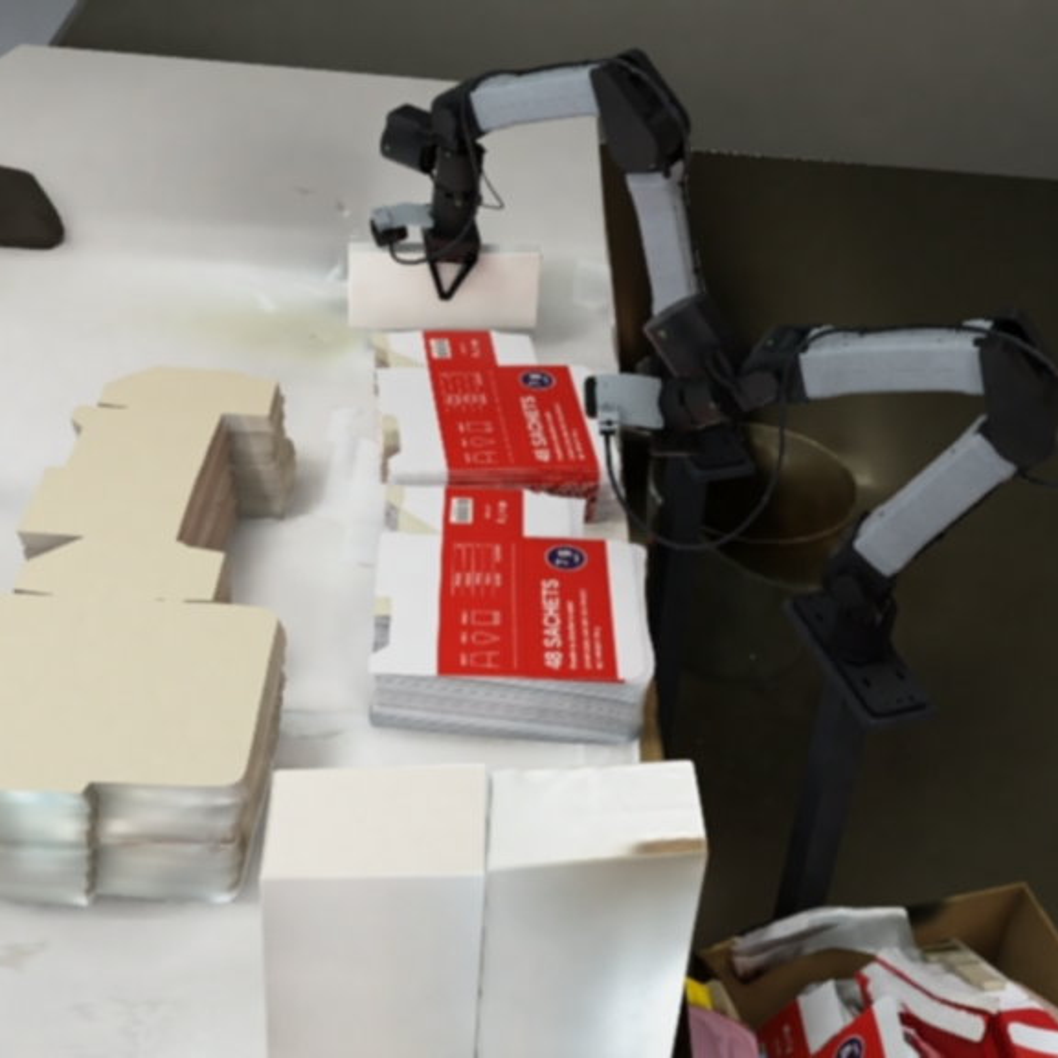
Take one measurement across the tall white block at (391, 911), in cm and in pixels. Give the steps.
Physical span ≈ 15.0 cm
Opposite edges: (260, 911), (484, 911)
Span in pixels = 484 - 260 = 224 px
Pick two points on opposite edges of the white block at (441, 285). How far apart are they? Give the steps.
Physical span ≈ 24.2 cm
Opposite edges: (348, 285), (538, 285)
Span in pixels = 538 - 348 = 190 px
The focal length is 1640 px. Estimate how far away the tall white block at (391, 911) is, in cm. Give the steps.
Distance from the camera = focal length × physical span / span in pixels = 1640 × 15.0 / 224 = 109.8 cm
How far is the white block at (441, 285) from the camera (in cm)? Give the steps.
Distance from the camera = focal length × physical span / span in pixels = 1640 × 24.2 / 190 = 208.9 cm
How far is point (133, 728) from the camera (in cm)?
137.5
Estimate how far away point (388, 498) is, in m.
1.779
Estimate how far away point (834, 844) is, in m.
1.921
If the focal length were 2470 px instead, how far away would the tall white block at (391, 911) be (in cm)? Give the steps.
Distance from the camera = focal length × physical span / span in pixels = 2470 × 15.0 / 224 = 165.4 cm
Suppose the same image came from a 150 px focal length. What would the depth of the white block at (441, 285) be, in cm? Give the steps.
Distance from the camera = focal length × physical span / span in pixels = 150 × 24.2 / 190 = 19.1 cm
